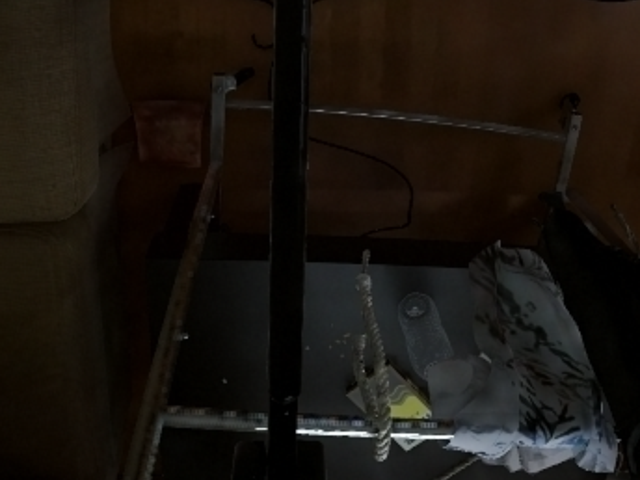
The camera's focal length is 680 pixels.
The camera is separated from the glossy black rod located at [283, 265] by 126 millimetres.
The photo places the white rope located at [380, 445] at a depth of 619 millimetres.
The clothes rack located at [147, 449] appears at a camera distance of 561 millimetres.
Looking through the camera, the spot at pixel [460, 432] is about 633 millimetres away.
